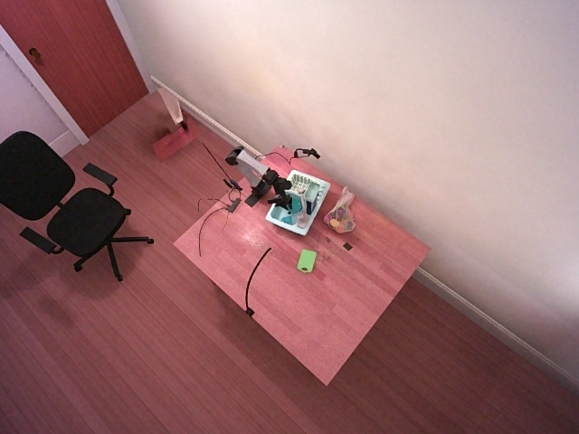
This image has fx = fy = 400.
[INFO] d(point (284, 183), the toy sink at (279, 214)): 0.29 metres
[INFO] the green cutting board at (308, 259) depth estimate: 2.35 metres
[INFO] sensor-to-toy sink at (279, 214) distance: 2.45 metres
[INFO] viewer distance to point (335, 110): 2.25 metres
[INFO] point (111, 217) distance from viewpoint: 2.84 metres
[INFO] point (353, 59) depth from viewpoint: 1.87 metres
[INFO] camera range to point (544, 294): 2.13 metres
